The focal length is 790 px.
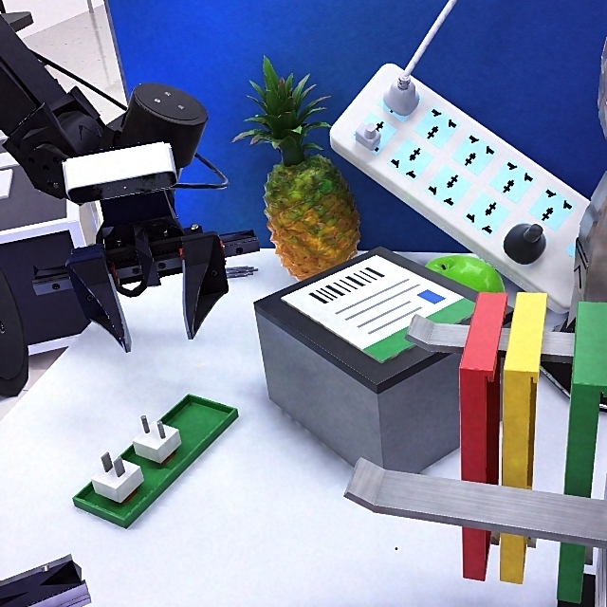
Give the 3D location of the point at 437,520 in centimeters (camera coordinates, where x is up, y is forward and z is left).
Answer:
(-7.2, 26.3, -4.5)

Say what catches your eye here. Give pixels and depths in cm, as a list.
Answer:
- pineapple (294, 188): 75.9 cm
- red case (473, 374): 32.5 cm
- yellow case (520, 357): 32.7 cm
- flat plug (115, 487): 55.2 cm
- card (358, 303): 58.5 cm

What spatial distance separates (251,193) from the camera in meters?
0.881

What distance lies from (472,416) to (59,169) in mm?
435

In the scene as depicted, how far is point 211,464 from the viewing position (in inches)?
23.57

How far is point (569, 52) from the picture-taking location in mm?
717

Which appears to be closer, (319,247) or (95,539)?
(95,539)

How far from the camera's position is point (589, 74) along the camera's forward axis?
28.41 inches

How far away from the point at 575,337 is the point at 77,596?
8.72 inches

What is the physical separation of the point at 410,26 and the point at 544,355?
49.8cm

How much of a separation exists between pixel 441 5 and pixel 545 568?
501 mm

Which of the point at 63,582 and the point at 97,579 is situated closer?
the point at 63,582

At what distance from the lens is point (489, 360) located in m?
0.328

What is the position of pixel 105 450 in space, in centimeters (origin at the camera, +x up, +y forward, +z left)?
(-11.7, 62.8, 15.8)

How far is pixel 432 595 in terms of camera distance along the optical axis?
47.4cm

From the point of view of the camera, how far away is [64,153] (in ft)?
2.097

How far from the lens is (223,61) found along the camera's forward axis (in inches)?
31.89

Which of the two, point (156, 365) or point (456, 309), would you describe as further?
point (156, 365)
